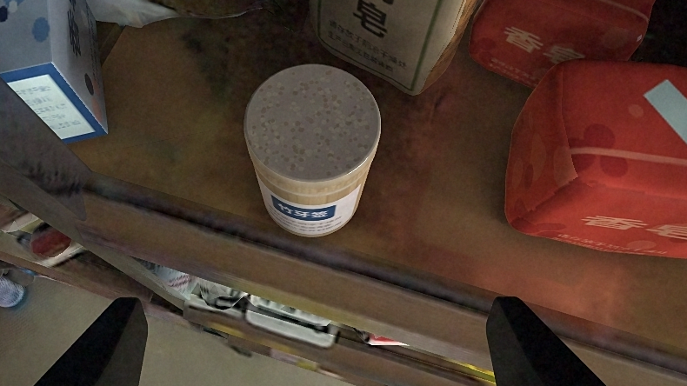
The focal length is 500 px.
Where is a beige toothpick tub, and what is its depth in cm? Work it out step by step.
Pixel: (306, 223)
Endpoints: (263, 200), (359, 201)
Span in pixels = sqrt((359 - 263)^2 + (201 - 200)^2) = 96 px
Actual span ≈ 4.0 cm
Distance = focal length * actual span / span in pixels = 500 * 4.0 / 96 = 20.8 cm
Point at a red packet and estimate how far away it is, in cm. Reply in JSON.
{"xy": [543, 4], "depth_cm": 21.3}
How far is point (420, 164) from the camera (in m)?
0.24
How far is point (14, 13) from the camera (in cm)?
20.5
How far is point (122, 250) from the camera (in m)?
0.26
